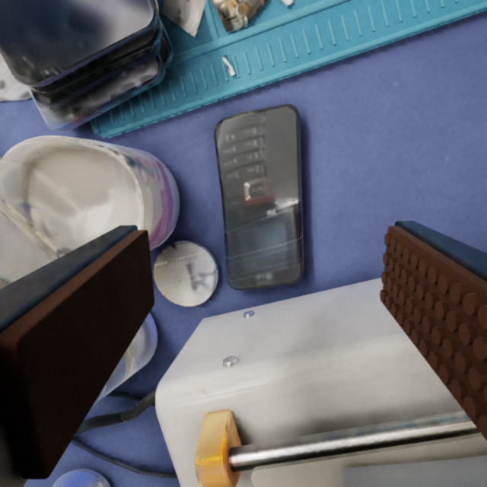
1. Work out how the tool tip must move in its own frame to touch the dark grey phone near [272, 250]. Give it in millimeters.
Right 8mm / down 34mm / forward 120mm
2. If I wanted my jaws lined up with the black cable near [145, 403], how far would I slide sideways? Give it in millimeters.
Left 66mm
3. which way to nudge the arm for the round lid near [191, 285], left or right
Left
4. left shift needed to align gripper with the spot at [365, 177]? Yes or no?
No
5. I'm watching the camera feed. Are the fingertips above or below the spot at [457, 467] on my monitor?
Above
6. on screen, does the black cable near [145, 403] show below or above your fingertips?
Below
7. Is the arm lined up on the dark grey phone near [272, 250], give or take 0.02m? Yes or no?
No
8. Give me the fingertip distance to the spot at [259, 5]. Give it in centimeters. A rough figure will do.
17cm
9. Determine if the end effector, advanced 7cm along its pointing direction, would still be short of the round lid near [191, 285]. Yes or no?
Yes
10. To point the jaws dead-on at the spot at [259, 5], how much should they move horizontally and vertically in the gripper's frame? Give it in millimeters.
Left 2mm / up 101mm
